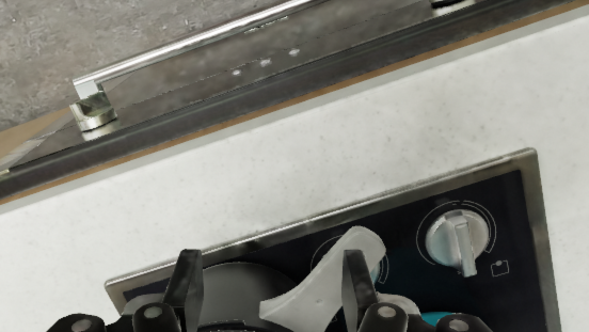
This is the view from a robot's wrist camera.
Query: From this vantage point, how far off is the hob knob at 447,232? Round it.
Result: approx. 13 inches
